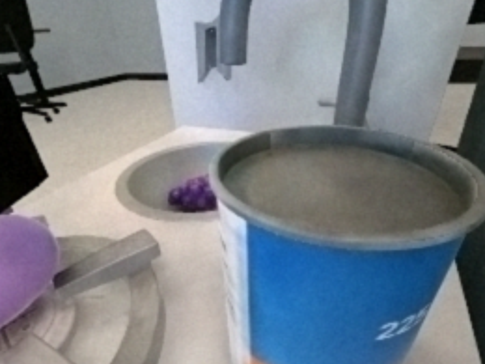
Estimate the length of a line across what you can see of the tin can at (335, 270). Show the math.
Physical size ≈ 5.5 cm
Edges: (216, 204), (424, 319)
Size in the image = √((424 - 216)² + (319 - 204)²) = 238 px
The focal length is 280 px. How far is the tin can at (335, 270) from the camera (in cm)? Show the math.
Depth = focal length · physical size / size in the image = 280 · 5.5 / 238 = 6.5 cm
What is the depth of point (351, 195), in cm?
7.2
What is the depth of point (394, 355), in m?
0.07
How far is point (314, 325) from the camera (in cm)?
6.3
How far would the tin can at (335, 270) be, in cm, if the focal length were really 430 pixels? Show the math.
Depth = focal length · physical size / size in the image = 430 · 5.5 / 238 = 9.9 cm
